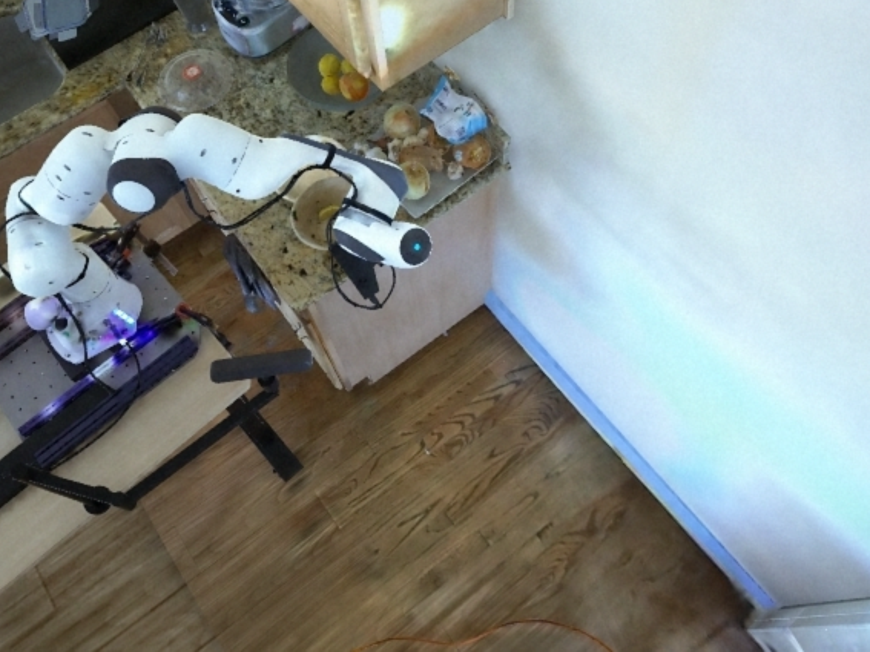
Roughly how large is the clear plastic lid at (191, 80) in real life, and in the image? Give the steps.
Real size ~ 21.5 cm
Opposite edges: (158, 80), (232, 80)
Apparent size = 232 - 158 = 74 px
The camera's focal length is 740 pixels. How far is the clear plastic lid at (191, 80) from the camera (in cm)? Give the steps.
Distance from the camera = focal length * real size / apparent size = 740 * 21.5 / 74 = 215.0 cm
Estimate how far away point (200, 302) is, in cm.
281.5
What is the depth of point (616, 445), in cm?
244.9
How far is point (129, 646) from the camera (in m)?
2.32
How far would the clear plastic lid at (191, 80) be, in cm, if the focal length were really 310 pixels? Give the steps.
Distance from the camera = focal length * real size / apparent size = 310 * 21.5 / 74 = 90.1 cm
